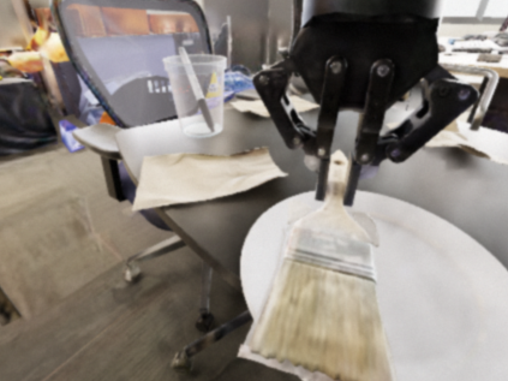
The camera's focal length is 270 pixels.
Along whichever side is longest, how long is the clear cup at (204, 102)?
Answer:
137 mm.
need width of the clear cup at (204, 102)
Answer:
73 mm.
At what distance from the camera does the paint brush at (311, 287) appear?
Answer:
135 mm.
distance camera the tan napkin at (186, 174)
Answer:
325 mm.
